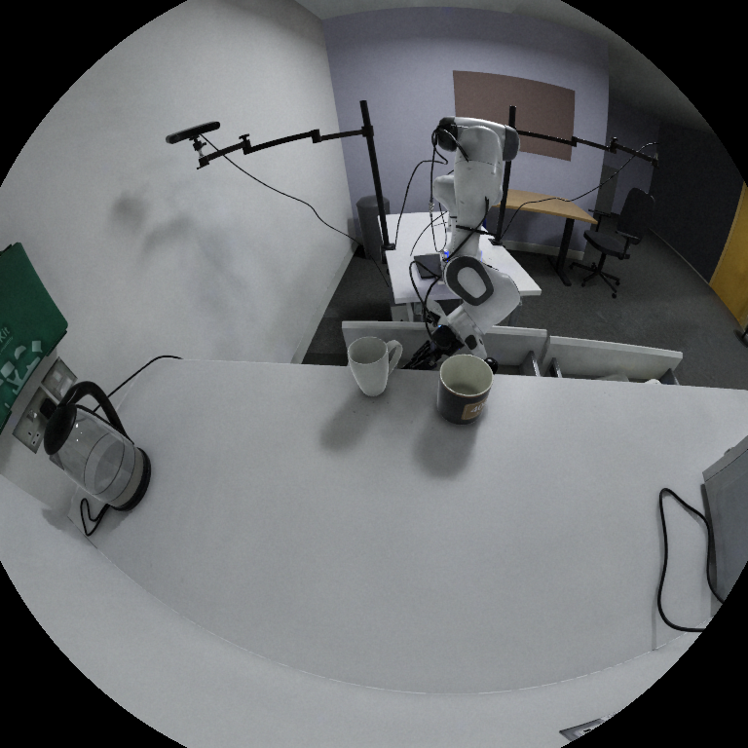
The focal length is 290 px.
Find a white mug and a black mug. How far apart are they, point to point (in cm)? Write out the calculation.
White mug: pixel (374, 370), depth ≈ 48.3 cm
Black mug: pixel (466, 371), depth ≈ 50.5 cm
Gap in the image plane ≈ 16.6 cm
Depth gap = 50.5 - 48.3 = 2.2 cm
Distance = sqrt(gap in the image plane^2 + depth gap^2) = sqrt(16.6^2 + 2.2^2) = 16.7 cm
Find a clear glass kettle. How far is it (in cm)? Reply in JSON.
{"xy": [103, 444], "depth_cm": 36.0}
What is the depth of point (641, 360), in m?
0.65
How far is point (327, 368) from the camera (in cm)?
61.8
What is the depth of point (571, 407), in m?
0.48
